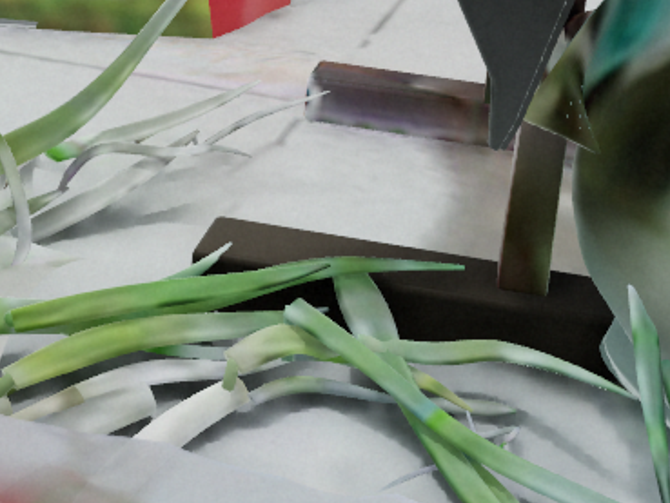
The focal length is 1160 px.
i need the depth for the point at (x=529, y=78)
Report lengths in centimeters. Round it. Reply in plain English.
Looks like 17 cm.

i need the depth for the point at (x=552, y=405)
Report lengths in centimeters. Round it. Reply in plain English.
Looks like 39 cm.

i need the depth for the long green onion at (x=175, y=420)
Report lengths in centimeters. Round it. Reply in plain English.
Looks like 34 cm.

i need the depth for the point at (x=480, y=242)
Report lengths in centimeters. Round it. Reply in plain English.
Looks like 49 cm.

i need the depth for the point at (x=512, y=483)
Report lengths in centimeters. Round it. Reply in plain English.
Looks like 35 cm.

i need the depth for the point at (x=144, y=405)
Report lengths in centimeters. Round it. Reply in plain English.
Looks like 35 cm.

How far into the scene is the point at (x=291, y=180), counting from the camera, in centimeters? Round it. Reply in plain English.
Its depth is about 53 cm.

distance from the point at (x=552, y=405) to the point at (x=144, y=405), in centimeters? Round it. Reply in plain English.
It comes to 14 cm.

